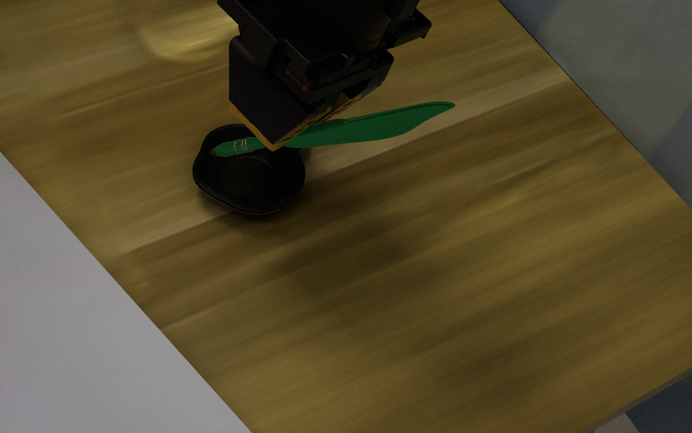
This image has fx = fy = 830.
| depth to the spot at column 411, row 372 | 49.8 cm. |
| est. distance the green feather quill pen located at column 412, row 114 to the spot at column 74, row 418 | 24.8 cm. |
| measured distance the spot at column 136, row 231 to the spot at column 411, row 372 | 19.6 cm. |
| the green feather quill pen located at column 412, row 114 depth | 40.5 cm. |
